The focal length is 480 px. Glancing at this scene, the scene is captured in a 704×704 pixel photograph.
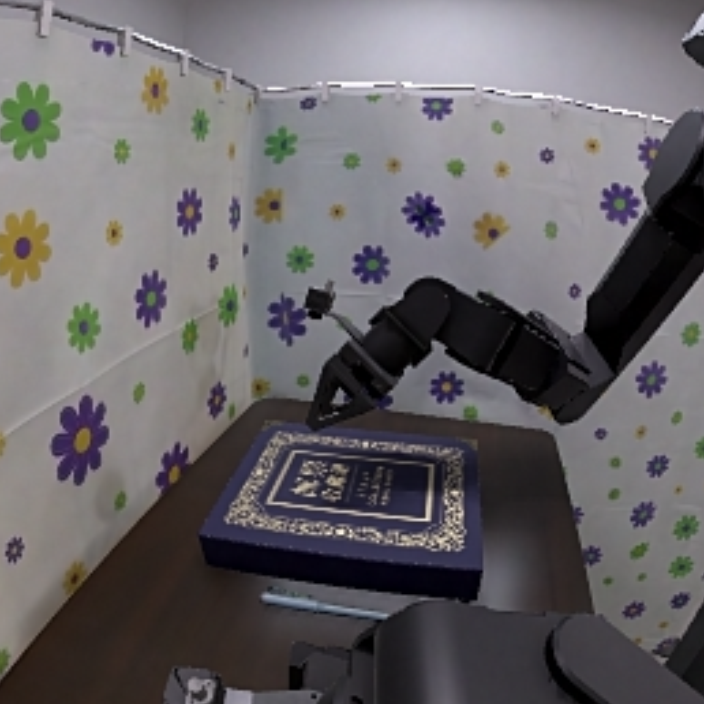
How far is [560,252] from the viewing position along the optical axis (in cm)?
78.6

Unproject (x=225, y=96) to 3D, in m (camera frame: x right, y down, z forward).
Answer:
(-0.202, -0.406, 0.680)

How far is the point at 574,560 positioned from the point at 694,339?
0.527 metres

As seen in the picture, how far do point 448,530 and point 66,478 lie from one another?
43.3cm

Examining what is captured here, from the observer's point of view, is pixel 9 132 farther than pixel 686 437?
No

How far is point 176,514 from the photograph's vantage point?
62.0 cm

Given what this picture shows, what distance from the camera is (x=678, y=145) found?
0.399 metres

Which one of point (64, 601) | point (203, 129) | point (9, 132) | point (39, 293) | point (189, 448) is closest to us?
point (9, 132)

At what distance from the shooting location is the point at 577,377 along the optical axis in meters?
0.563

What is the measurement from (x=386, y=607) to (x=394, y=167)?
0.692 m

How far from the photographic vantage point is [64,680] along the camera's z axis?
1.127 feet

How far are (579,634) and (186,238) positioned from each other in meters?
0.658

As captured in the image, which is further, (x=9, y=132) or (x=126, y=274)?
(x=126, y=274)

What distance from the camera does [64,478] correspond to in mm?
449

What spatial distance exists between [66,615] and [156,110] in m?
0.601

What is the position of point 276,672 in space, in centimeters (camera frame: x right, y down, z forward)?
(-7.8, 29.9, 38.4)

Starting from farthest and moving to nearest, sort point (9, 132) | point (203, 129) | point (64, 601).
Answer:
point (203, 129), point (64, 601), point (9, 132)

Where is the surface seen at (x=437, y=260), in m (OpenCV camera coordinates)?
(0.148, -0.163, 0.834)

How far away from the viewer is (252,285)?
3.080ft

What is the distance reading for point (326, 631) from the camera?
0.436 meters

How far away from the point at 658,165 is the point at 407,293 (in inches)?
12.77

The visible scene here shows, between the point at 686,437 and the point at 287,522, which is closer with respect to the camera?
the point at 287,522

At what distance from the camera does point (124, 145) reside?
48.1cm
